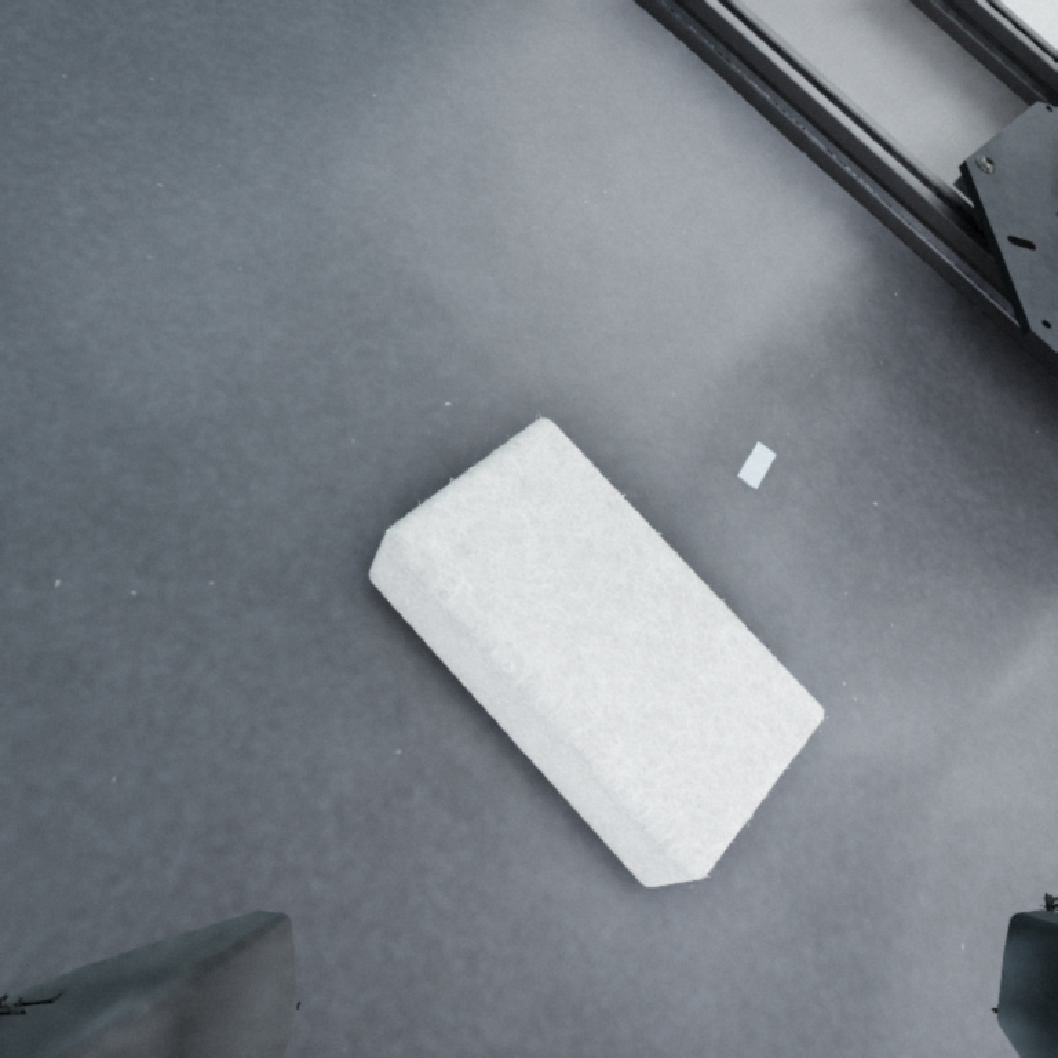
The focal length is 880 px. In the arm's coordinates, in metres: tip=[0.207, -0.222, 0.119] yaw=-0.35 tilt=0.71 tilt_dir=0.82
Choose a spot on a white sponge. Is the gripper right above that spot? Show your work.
White sponge: at (659, 695)
Where the gripper would land: (389, 948)
Gap right in the picture ≈ 0.054 m
Gap up in the picture ≈ 0.054 m
Picture right, in the arm's axes = (cos(yaw), sin(yaw)) = (cos(-0.35), sin(-0.35)) = (0.939, -0.343)
Picture up, in the arm's axes = (-sin(yaw), cos(yaw)) = (0.343, 0.939)
Move = gap right × picture right + gap up × picture up = 0.054 × (0.939, -0.343) + 0.054 × (0.343, 0.939) = (0.069, 0.032) m
New position = tip + move = (0.207, -0.222) + (0.069, 0.032) = (0.276, -0.190) m
Distance to move = √(0.069² + 0.032²) = 0.076 m
Lined up (within 0.02 m)? 0.076 ≥ 0.02, so no
